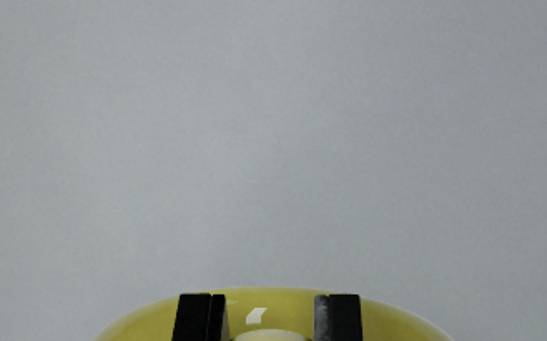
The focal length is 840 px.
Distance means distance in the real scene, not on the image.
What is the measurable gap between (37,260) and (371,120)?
11.8cm

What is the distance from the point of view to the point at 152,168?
28.0cm

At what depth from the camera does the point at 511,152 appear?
0.27 meters

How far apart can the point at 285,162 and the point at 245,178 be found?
0.047 ft

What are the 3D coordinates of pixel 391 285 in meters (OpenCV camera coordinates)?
(0.037, 0.036, 0.259)

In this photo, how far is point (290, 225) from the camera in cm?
26.9

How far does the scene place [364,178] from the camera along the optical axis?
0.898 ft

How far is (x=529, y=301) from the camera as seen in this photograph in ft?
0.83

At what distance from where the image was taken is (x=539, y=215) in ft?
0.87

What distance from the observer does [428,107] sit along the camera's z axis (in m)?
0.28

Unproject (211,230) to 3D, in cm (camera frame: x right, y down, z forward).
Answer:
(-2.0, 1.9, 27.0)

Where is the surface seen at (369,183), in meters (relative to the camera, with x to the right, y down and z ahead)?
(0.032, 0.004, 0.273)

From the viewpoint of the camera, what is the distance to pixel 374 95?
28.6 centimetres

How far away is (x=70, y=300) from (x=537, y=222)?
14.9 cm

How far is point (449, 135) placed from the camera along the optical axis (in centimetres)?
27.8
